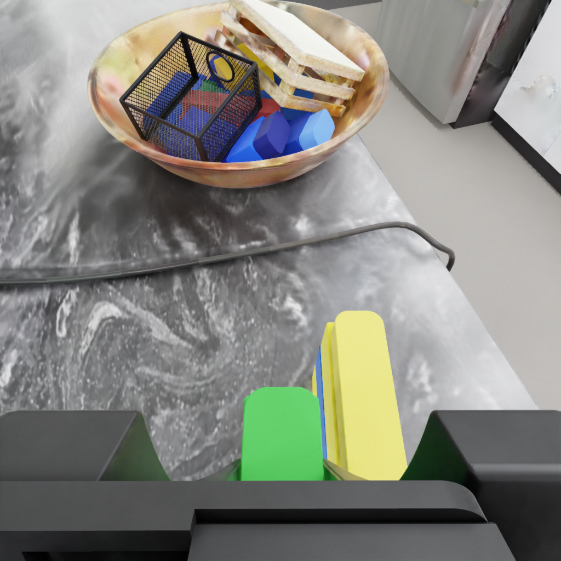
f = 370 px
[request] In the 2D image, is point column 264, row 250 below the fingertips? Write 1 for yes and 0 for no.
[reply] 0
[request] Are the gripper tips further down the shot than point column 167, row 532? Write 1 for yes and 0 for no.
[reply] 0
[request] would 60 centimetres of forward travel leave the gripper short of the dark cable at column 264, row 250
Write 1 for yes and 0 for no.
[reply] 0
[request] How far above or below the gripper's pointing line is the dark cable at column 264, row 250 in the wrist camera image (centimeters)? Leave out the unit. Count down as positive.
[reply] -0.2
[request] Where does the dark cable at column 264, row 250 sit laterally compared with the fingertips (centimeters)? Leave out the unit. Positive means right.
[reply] -1.5
